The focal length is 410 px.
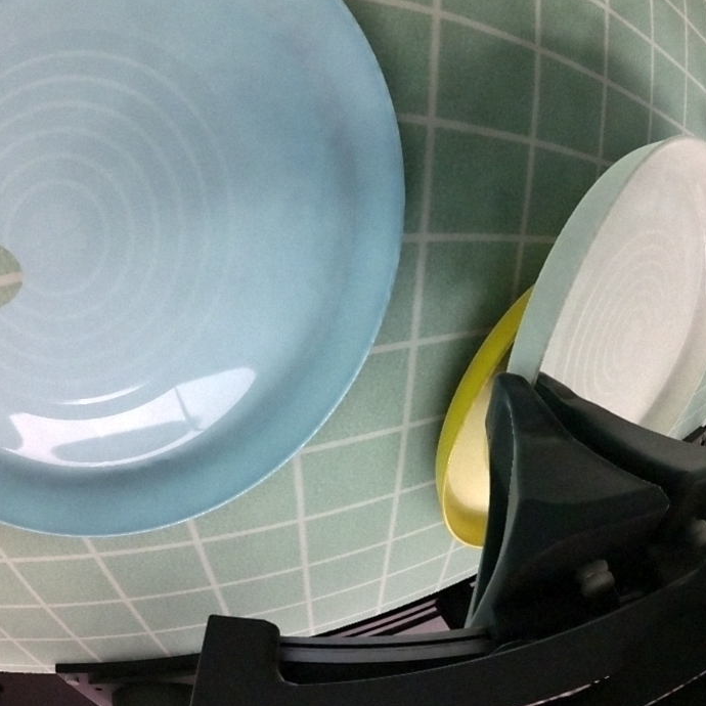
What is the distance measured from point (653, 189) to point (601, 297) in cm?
5.2

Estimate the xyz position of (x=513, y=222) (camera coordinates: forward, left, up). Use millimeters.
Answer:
(144, -62, 50)

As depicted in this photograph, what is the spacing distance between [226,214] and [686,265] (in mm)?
211

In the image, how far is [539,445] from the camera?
74 mm

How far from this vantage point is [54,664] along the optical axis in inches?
6.15

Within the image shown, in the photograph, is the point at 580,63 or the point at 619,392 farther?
the point at 619,392

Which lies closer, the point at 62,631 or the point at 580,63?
the point at 580,63

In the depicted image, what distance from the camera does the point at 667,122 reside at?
0.155 m

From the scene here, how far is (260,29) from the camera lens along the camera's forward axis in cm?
8.1

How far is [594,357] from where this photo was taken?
0.484 ft

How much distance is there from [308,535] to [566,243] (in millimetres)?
159

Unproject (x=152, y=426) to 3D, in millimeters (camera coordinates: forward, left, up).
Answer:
(119, 64, -24)

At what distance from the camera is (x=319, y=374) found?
0.124 m

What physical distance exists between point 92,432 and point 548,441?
0.422 feet

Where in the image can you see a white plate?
[614, 279]

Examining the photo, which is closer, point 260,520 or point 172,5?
point 172,5

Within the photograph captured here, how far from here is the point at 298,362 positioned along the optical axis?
12.8 centimetres

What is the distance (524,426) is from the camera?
3.32 inches
